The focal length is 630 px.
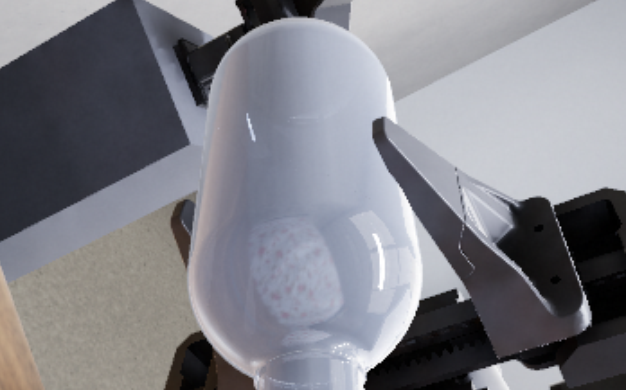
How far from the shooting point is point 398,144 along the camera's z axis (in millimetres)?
166

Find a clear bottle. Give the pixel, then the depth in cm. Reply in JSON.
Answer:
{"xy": [297, 189], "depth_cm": 15.0}

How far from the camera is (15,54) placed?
1.408 m

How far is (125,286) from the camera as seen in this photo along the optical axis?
181.1 centimetres

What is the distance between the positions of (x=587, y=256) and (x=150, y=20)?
1.490 feet

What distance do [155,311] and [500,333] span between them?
180.2 centimetres

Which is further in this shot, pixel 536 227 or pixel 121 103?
pixel 121 103

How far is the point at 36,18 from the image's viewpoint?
1316 mm

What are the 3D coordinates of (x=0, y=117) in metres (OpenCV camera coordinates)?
(-0.272, -0.067, 0.594)

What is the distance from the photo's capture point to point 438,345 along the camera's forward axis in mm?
230

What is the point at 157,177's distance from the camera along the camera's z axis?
22.99 inches

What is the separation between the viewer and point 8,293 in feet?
0.984

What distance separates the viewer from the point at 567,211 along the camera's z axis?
211 millimetres

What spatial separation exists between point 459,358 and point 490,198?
0.054 m

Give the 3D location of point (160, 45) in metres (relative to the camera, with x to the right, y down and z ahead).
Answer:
(-0.127, -0.127, 0.561)

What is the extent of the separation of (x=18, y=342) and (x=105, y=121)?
297 mm
